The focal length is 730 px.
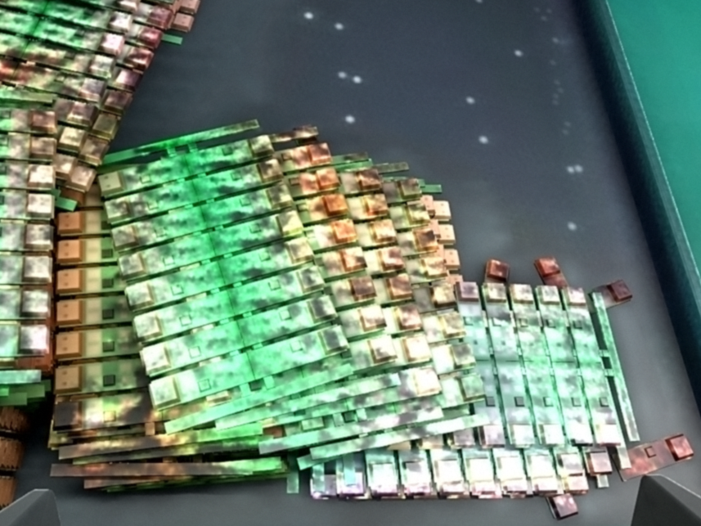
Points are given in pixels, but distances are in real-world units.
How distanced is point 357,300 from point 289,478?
0.066 meters

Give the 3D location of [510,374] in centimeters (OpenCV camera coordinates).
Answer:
(6.0, 4.2, 27.5)

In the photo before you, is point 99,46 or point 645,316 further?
point 645,316

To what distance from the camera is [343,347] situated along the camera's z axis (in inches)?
9.50

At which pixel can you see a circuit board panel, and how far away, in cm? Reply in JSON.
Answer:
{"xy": [225, 211], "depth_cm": 26.3}

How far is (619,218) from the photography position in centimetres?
33.0

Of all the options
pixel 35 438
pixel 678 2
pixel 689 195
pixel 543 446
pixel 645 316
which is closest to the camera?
pixel 35 438

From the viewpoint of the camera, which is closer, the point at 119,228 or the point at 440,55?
the point at 119,228

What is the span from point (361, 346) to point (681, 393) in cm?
14.0

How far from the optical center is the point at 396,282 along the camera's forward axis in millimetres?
263

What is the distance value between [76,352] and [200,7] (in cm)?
18.9

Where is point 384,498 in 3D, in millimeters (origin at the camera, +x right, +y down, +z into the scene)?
(12, 82, 254)

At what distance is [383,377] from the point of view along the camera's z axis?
0.797 feet

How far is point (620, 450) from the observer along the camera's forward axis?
27.4 centimetres

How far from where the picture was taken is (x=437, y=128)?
33.6 cm

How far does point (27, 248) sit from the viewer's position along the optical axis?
0.743ft

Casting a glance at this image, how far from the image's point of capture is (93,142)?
0.847 feet

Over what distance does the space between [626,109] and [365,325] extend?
0.597 feet
